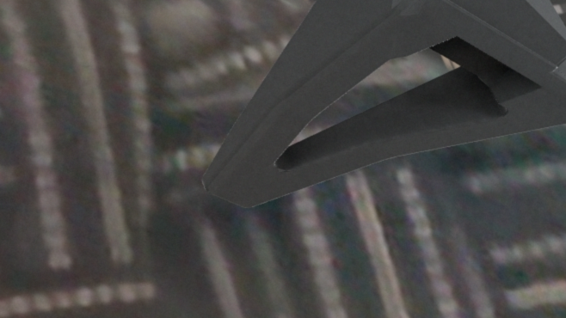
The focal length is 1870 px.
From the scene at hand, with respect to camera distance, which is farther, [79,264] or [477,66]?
[79,264]

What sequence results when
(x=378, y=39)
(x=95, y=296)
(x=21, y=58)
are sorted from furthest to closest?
(x=21, y=58), (x=95, y=296), (x=378, y=39)

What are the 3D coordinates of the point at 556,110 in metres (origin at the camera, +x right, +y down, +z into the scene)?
(0.055, -0.010, 0.377)

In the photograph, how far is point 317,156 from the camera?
38.9cm

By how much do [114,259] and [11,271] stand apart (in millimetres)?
36

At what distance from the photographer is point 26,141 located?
674mm

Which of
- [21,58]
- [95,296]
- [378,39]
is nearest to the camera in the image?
[378,39]

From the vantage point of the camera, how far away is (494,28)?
1.140 ft

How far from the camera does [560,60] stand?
1.189ft

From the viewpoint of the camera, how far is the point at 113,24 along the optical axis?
2.348 feet

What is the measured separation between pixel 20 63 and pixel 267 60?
0.095m

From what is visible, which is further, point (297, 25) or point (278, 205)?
point (297, 25)

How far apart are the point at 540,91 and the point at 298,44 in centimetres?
4.9

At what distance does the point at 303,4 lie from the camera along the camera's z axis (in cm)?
74.2

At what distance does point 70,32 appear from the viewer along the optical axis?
27.91 inches

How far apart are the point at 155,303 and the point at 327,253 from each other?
0.067 m

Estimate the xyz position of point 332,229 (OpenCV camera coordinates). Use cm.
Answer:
(1.8, 2.6, 68.3)

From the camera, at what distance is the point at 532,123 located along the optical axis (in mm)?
381

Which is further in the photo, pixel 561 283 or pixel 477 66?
pixel 561 283

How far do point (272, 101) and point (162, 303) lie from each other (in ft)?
0.967

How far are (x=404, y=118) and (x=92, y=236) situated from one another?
29.2 cm

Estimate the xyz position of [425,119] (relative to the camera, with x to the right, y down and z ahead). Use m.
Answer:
(0.029, -0.008, 0.384)

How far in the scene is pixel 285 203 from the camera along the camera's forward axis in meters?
0.685
